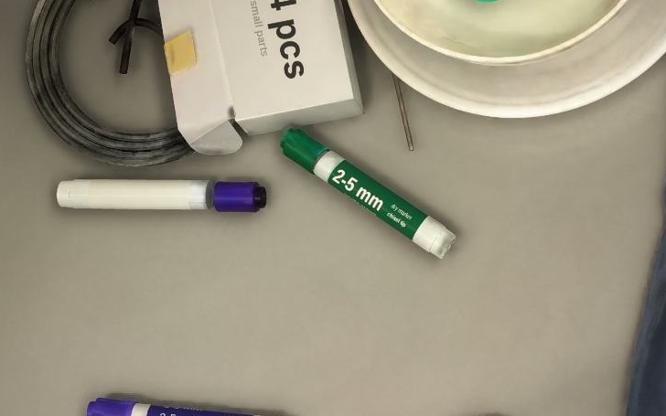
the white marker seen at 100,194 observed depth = 1127 millimetres
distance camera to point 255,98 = 1105 millimetres
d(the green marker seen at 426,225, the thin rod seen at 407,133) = 65 millimetres
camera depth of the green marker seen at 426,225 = 1077 millimetres
